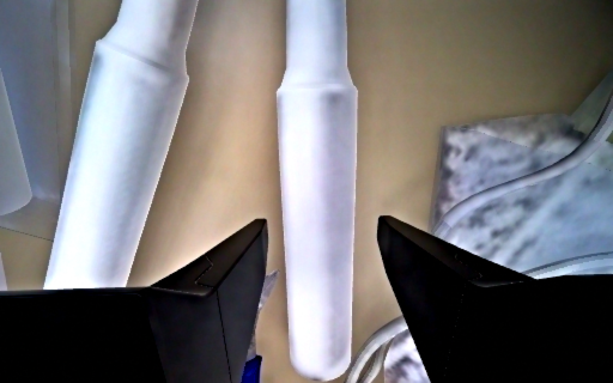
**From the end effector's own viewpoint, up or down to point at the white cylindrical handle at [321, 91]?**
up

**From the end effector's own viewpoint, up or down to point at the white cord at [503, 188]?**
up

**From the end effector's own viewpoint, up or down to point at the surface at [169, 24]?**
up

**From the end effector's own viewpoint, up or down to point at the surface at [331, 105]?**
up

